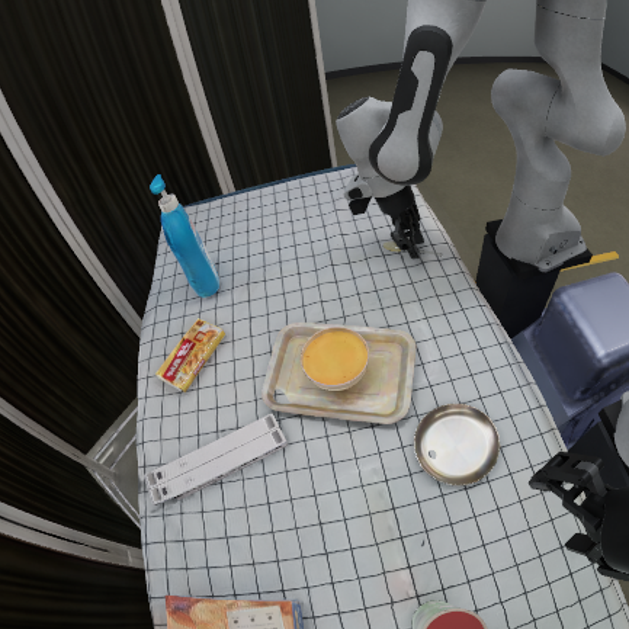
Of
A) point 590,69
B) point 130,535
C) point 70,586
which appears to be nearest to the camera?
point 590,69

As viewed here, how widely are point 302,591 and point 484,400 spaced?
0.43 m

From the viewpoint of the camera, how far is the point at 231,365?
0.77 m

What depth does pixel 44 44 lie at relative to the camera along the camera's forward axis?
26.70 inches

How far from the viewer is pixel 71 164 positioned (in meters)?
0.91

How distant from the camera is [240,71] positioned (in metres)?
1.15

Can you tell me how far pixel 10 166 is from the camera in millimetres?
765

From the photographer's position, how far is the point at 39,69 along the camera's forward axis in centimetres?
70.7

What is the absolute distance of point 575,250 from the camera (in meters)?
0.77

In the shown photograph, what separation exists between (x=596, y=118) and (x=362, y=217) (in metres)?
0.60

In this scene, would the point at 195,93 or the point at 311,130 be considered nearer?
the point at 195,93

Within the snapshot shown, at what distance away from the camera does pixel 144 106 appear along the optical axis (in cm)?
99.3

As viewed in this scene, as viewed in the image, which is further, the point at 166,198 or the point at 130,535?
the point at 130,535

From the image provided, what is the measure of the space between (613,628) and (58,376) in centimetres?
147.9

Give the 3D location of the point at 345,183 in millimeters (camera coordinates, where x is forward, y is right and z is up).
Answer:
(1064, 79, 358)

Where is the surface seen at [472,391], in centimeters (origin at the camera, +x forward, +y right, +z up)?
(64.4, 26.9, -13.2)

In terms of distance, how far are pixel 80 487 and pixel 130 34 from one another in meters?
1.28
